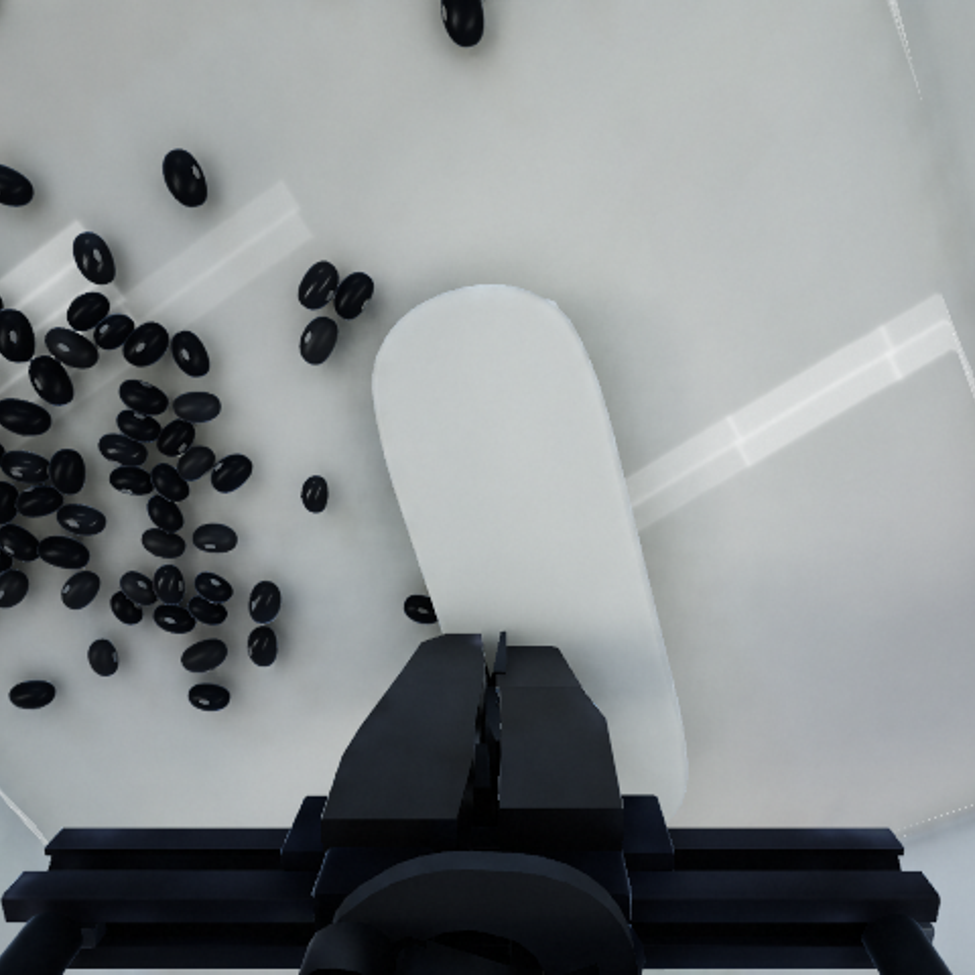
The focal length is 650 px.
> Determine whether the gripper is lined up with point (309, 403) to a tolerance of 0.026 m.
nope
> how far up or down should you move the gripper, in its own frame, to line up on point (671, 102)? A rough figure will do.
up by 0.10 m
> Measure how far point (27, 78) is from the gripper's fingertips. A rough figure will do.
approximately 0.13 m
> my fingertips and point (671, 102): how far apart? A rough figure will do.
approximately 0.11 m
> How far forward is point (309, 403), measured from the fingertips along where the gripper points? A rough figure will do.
approximately 0.03 m
